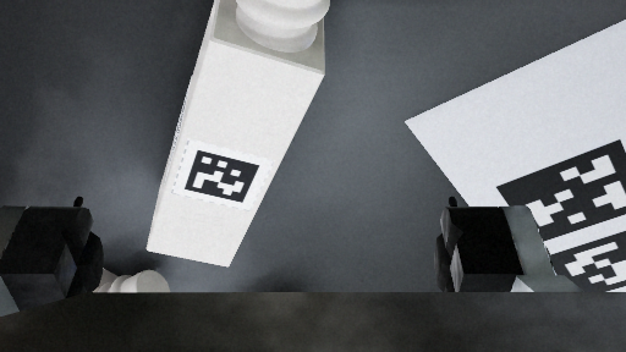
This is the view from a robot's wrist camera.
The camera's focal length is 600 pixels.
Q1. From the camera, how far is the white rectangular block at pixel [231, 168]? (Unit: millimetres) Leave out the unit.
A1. 187

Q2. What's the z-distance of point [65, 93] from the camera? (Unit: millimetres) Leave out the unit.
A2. 207

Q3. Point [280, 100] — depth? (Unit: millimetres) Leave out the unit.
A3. 167

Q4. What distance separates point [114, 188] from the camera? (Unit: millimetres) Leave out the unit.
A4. 245

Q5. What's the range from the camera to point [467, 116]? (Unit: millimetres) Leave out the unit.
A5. 214

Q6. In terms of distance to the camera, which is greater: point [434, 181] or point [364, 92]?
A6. point [434, 181]

